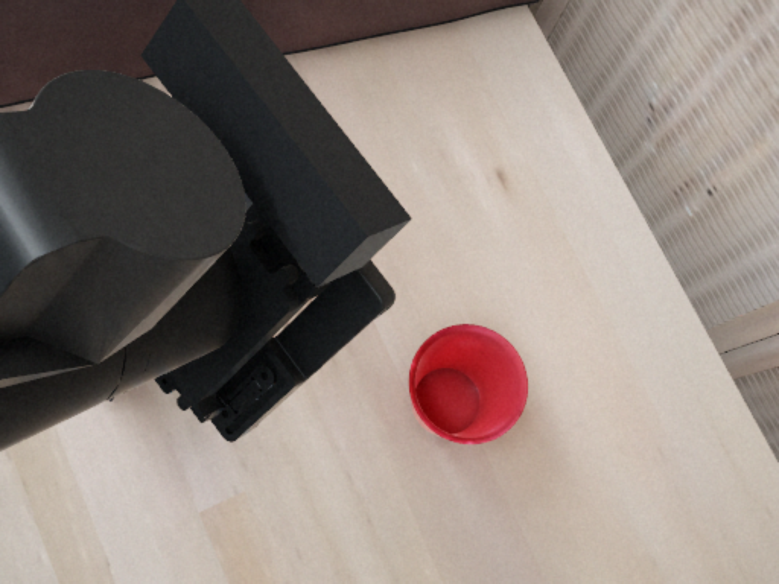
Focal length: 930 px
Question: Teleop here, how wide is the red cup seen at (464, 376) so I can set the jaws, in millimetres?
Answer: 76

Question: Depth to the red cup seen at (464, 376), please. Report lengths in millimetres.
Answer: 672

